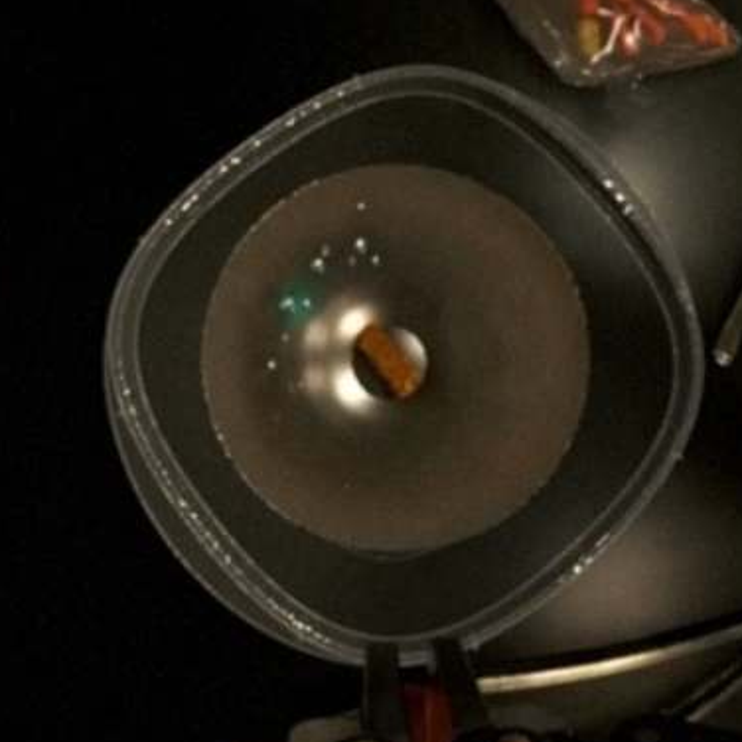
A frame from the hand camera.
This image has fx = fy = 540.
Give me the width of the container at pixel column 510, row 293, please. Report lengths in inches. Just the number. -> 5.1
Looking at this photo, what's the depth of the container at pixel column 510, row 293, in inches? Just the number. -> 7.8
